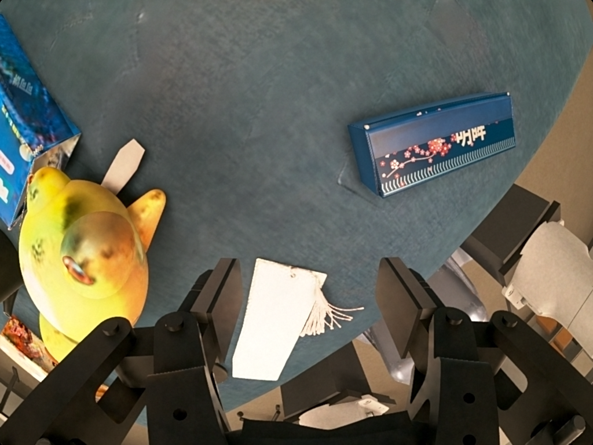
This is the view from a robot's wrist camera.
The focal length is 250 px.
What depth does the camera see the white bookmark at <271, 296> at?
about 248 mm
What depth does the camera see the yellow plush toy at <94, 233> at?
about 102 mm
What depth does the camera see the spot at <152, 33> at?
about 128 mm
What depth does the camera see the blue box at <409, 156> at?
about 165 mm
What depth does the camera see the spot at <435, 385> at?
about 37 mm
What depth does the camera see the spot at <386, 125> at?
about 154 mm
